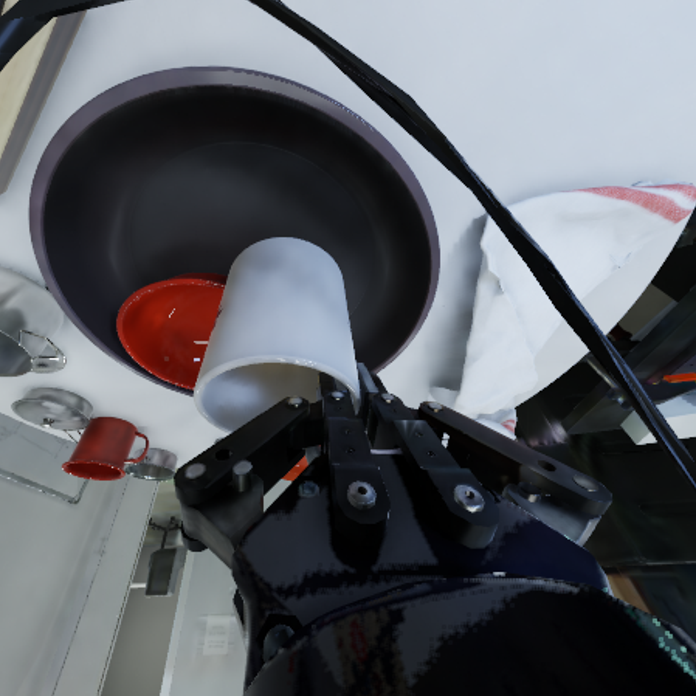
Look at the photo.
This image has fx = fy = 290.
(1) Estimate how far the red mug at 113,448 lies from the round metal cookware at 44,417 in the physical scene. [metres]
Solution: Approximately 0.106 meters
(2) what is distance of pixel 634,237 to the camera
[metres]
Solution: Approximately 0.283 meters
(3) Please report the distance between the lens and the red mug at 113,448. [metres]
Solution: Approximately 0.407 meters
